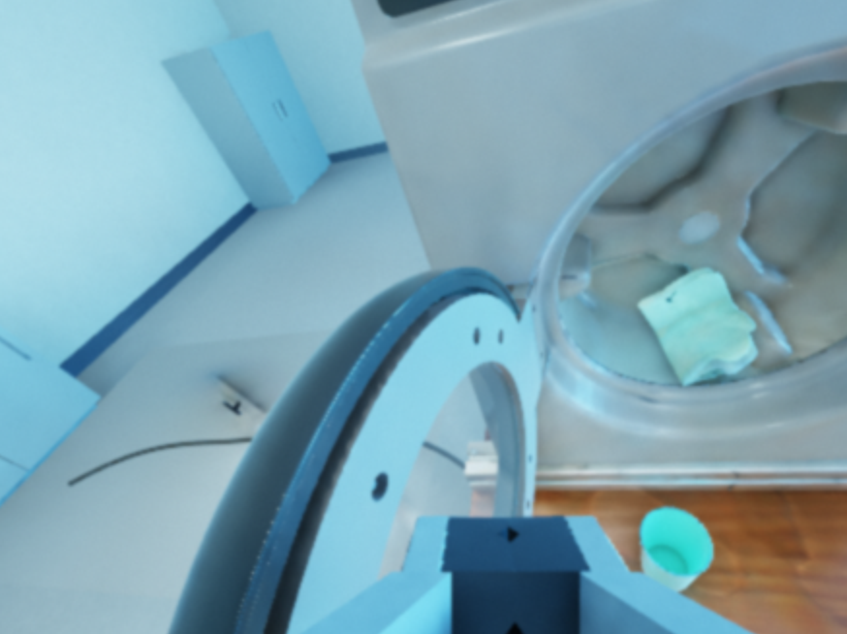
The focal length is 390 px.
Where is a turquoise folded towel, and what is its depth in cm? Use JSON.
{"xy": [681, 318], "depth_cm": 36.6}
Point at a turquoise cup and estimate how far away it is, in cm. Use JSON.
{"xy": [679, 534], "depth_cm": 32.4}
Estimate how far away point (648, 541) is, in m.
0.338
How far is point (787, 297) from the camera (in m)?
0.343
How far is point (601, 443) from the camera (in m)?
0.346
